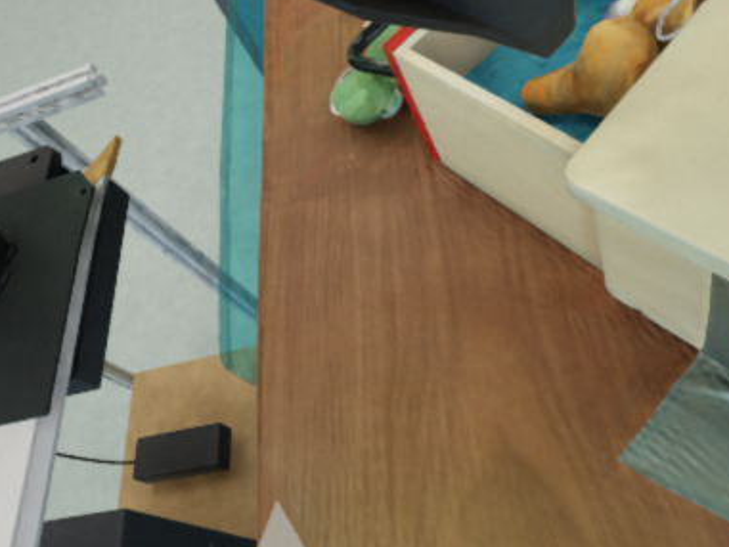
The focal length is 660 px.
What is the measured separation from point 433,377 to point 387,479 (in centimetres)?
4.8

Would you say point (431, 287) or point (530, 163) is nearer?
point (530, 163)

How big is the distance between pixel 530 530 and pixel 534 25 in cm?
18.9

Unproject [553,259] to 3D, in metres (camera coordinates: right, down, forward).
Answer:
(0.088, -0.007, 0.310)

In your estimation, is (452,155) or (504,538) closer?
(504,538)

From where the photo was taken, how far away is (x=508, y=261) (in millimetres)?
318

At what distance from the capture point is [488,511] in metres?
0.273

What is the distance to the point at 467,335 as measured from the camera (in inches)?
12.16

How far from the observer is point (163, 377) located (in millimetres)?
1058

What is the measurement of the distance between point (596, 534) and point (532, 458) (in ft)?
0.115

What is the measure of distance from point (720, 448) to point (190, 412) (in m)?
0.866

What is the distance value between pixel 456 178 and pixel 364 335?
9.6 centimetres

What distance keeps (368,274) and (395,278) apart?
1.5cm

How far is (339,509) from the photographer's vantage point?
0.969 ft

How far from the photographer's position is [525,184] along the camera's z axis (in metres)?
0.288

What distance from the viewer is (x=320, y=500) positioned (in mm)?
300

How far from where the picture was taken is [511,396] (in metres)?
0.289

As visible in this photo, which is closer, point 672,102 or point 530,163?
point 672,102

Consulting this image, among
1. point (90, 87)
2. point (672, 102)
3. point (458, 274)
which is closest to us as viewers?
point (672, 102)

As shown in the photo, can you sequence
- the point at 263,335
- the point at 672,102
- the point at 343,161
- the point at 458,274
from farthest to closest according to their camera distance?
the point at 343,161, the point at 263,335, the point at 458,274, the point at 672,102

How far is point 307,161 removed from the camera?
0.394 meters

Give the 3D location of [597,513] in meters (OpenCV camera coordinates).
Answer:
(0.088, 0.090, 0.259)

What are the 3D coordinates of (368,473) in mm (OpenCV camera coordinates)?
(2, 87, 298)
